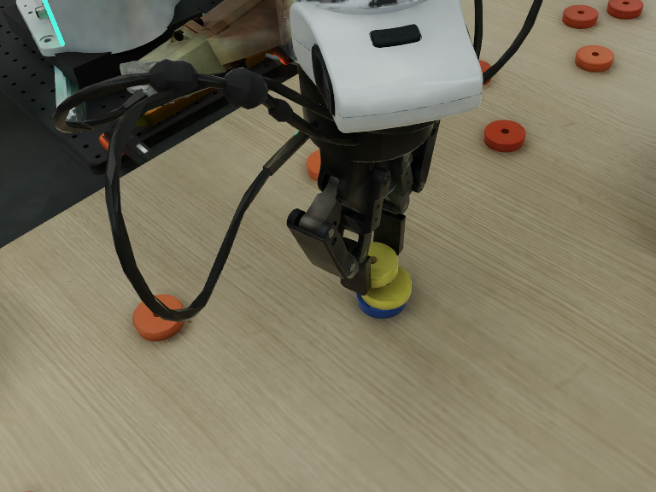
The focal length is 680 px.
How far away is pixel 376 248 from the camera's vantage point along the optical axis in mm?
485

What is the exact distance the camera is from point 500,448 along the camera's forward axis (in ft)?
1.365

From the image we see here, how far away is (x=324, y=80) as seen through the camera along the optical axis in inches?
12.03

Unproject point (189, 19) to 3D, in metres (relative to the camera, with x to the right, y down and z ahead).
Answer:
(-0.164, -0.268, 0.807)

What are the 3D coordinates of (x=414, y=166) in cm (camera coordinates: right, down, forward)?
(5.8, -5.4, 45.9)

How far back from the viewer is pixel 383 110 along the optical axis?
283 millimetres

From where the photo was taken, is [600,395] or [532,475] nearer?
[532,475]

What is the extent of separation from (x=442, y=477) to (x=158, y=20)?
605mm

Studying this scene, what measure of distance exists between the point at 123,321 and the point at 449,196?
28.1cm

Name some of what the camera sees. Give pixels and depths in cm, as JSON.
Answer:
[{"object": "blue disc", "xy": [383, 313], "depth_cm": 48.6}, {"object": "orange disc", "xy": [500, 138], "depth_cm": 60.7}]

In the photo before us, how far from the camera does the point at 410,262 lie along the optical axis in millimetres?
527

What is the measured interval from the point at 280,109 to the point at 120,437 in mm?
259

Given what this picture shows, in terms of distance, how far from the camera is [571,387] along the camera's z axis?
0.442m

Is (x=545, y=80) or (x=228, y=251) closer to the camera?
(x=228, y=251)

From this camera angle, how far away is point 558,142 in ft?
2.016

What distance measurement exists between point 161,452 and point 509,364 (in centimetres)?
23.4

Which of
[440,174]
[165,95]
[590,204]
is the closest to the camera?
[165,95]

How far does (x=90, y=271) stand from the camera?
1.789ft
